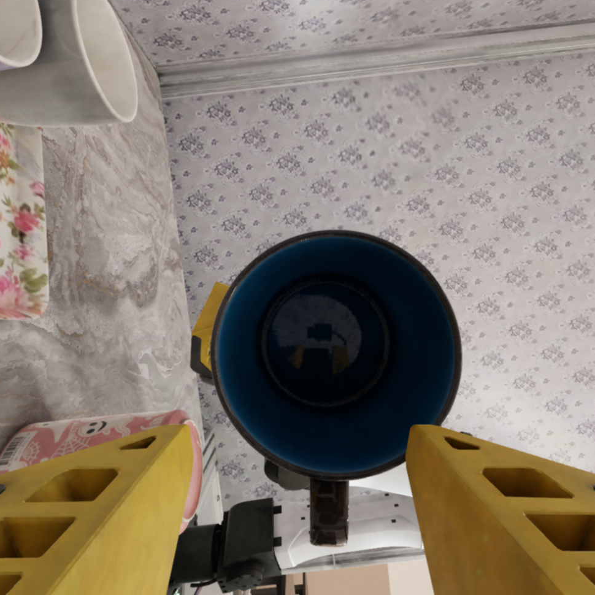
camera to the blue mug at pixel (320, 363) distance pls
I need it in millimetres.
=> The camera is 210 mm from the blue mug at pixel (320, 363).
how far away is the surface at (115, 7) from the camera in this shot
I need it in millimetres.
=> Close to 562 mm.
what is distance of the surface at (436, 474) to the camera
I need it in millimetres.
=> Close to 74 mm.
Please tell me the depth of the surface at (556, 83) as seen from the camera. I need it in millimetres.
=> Close to 774 mm.
